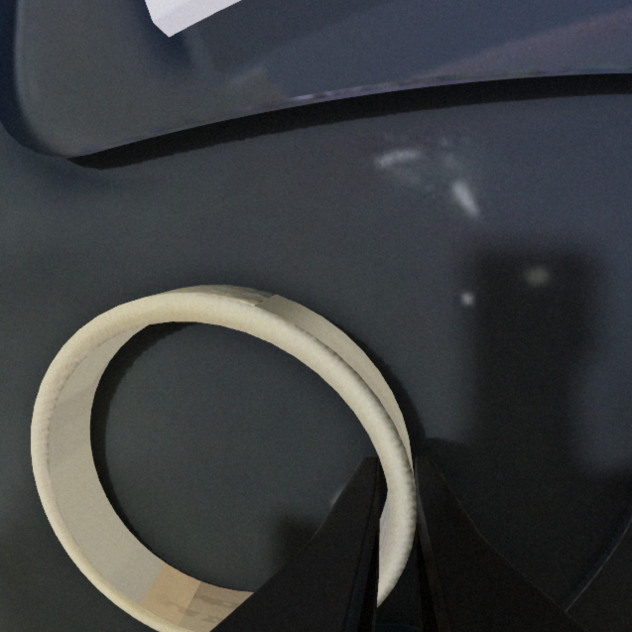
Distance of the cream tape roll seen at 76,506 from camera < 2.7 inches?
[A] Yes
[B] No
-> B
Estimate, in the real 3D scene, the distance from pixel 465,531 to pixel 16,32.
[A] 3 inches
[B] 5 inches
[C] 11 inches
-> B
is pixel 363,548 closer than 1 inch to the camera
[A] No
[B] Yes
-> A
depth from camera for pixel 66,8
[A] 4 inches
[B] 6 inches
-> A
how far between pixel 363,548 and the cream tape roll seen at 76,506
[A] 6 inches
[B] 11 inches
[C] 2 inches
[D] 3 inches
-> D
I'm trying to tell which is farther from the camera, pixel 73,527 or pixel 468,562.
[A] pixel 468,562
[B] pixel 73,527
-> B
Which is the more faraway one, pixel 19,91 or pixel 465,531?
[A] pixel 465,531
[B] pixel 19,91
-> B
